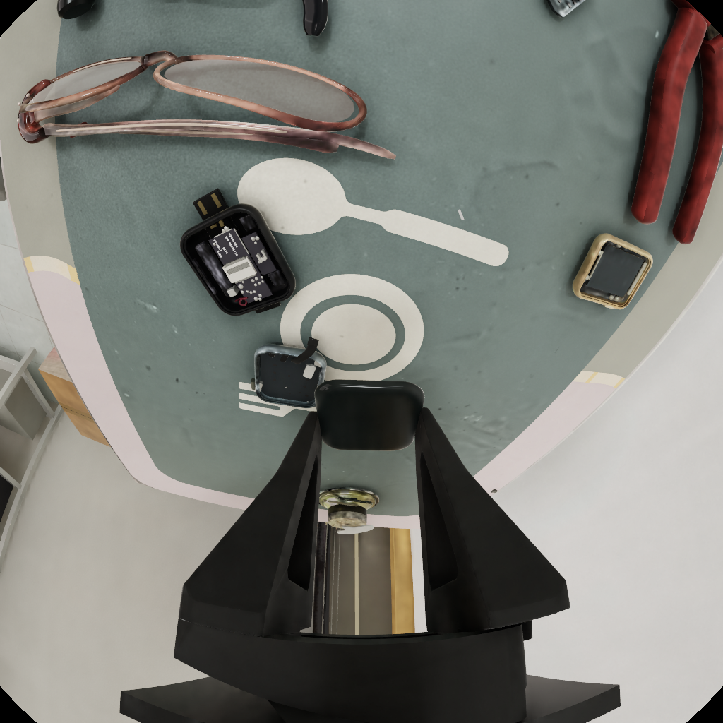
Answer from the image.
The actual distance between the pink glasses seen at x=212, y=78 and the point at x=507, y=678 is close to 16.3 centimetres.
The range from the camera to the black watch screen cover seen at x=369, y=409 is 10.9 centimetres.
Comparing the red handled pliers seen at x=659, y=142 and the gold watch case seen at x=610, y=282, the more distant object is the gold watch case.
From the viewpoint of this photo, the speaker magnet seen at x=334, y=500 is 30.2 centimetres away.
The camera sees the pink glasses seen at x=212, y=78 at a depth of 6.7 centimetres.
